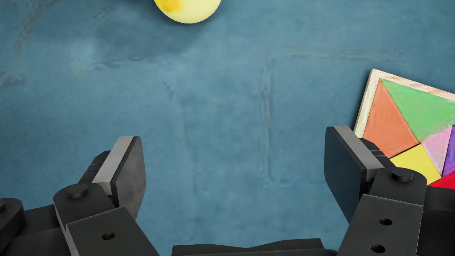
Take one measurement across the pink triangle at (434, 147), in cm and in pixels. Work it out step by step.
Actual size ≈ 2.2 cm
Edge pixels: (422, 145), (446, 150)
Size in pixels = √((446 − 422)² + (150 − 145)²) = 25 px
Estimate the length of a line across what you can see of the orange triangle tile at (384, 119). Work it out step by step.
Actual size ≈ 4.1 cm
Edge pixels: (364, 132), (399, 110)
Size in pixels = √((399 − 364)² + (132 − 110)²) = 41 px
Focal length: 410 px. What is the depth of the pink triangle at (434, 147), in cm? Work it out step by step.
Depth = focal length × actual size ÷ size in pixels = 410 × 2.2 ÷ 25 = 36.1 cm
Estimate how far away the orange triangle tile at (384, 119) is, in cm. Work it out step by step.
Depth = focal length × actual size ÷ size in pixels = 410 × 4.1 ÷ 41 = 41.0 cm
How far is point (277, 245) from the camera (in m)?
0.08
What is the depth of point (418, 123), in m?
0.38
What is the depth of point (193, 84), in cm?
40.5
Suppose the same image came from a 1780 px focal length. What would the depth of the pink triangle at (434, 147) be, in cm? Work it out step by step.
Depth = focal length × actual size ÷ size in pixels = 1780 × 2.2 ÷ 25 = 156.6 cm
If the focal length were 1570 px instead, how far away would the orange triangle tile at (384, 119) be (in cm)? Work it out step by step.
Depth = focal length × actual size ÷ size in pixels = 1570 × 4.1 ÷ 41 = 157.0 cm
